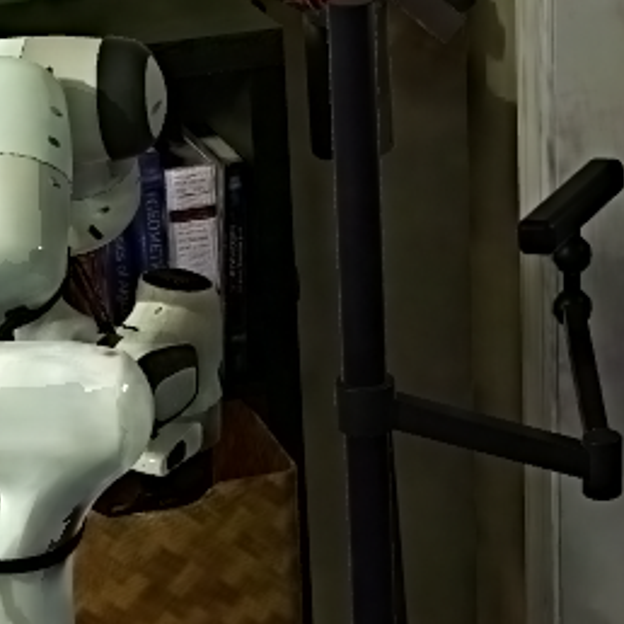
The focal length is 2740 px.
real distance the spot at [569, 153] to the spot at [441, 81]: 0.27 metres
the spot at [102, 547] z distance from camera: 2.68 metres
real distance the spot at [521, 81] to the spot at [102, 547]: 0.75 metres
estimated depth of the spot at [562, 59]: 3.00 metres
